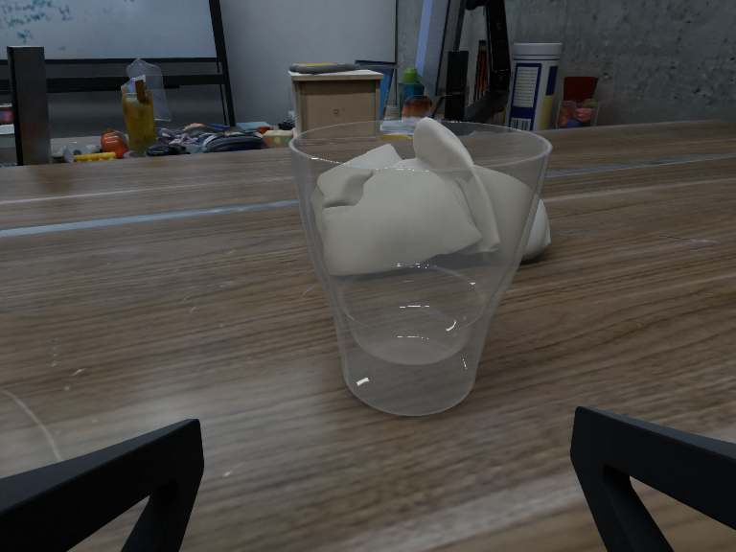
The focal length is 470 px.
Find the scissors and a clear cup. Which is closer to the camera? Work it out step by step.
Scissors: at (331, 66), depth ≈ 76.1 cm
Clear cup: at (446, 193), depth ≈ 13.2 cm
Comparison: 13.2 < 76.1
Closer to the camera: clear cup
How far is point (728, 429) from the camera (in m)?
0.185
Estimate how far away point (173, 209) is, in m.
0.437
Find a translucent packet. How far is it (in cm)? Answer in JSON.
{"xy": [142, 98], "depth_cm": 78.0}
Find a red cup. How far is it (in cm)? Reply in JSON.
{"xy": [579, 85], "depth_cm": 113.1}
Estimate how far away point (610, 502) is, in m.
0.094
